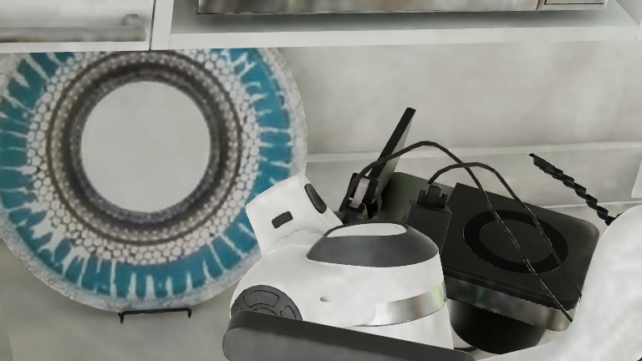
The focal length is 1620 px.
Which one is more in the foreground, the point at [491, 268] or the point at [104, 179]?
the point at [491, 268]

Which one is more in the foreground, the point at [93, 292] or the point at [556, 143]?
the point at [93, 292]

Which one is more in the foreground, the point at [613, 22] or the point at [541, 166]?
the point at [541, 166]

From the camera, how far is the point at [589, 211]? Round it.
about 2.5 m

